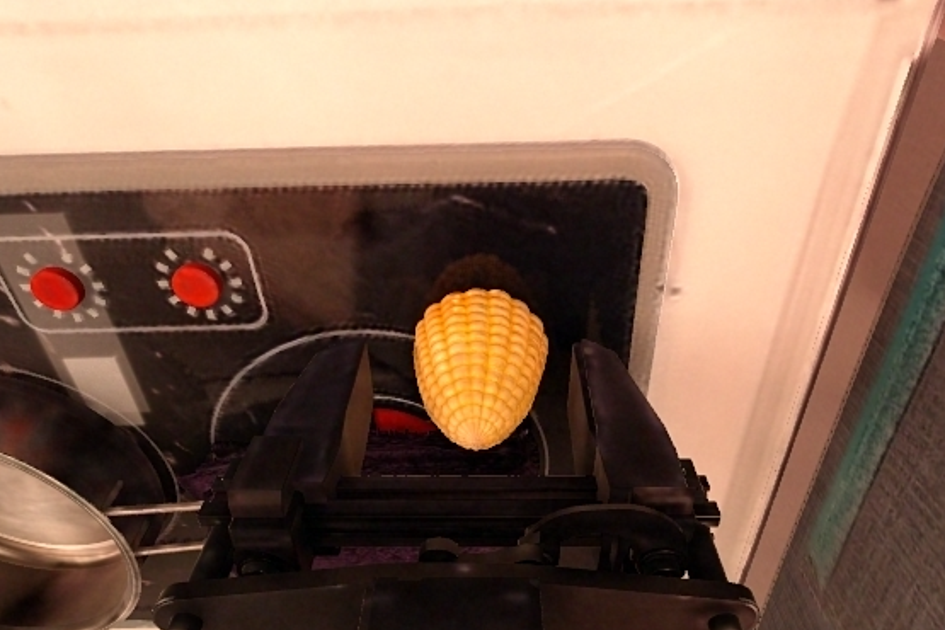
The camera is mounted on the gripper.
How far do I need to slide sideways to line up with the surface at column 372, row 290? Left by 1.0 in
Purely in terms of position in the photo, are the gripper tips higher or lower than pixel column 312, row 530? Higher
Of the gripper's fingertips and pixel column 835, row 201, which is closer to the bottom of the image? The gripper's fingertips
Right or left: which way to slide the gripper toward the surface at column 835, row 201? Right
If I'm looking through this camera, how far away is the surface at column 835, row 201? ~5.9 in
